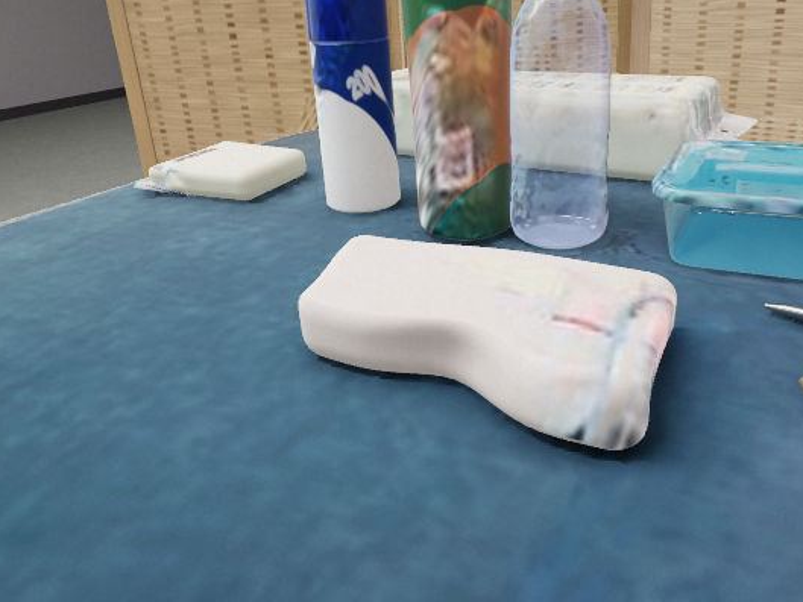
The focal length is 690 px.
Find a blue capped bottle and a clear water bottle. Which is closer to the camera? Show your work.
Blue capped bottle: pixel (363, 182), depth ≈ 46.4 cm
Clear water bottle: pixel (565, 117), depth ≈ 36.7 cm
Depths: 36.7 < 46.4
Closer: clear water bottle
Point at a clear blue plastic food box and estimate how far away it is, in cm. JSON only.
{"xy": [770, 235], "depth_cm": 34.1}
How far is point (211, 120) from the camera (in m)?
1.151
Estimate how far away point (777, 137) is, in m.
1.198
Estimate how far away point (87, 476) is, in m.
0.232
